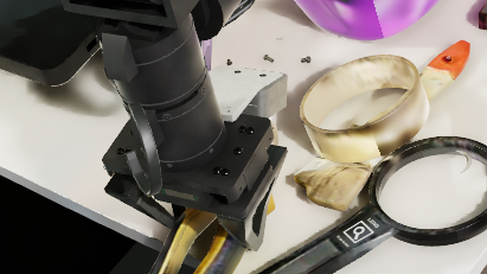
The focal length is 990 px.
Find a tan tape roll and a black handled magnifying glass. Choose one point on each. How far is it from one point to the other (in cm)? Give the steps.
Tan tape roll: at (312, 114), depth ≈ 77.1 cm
Black handled magnifying glass: at (423, 188), depth ≈ 69.4 cm
Offset in the image plane ≈ 8.9 cm
Depth offset = 77.1 - 69.4 = 7.7 cm
Distance = √(offset in the image plane² + depth offset²) = √(8.9² + 7.7²) = 11.8 cm
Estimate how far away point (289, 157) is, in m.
0.77
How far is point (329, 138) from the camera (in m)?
0.72
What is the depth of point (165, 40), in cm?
56.9
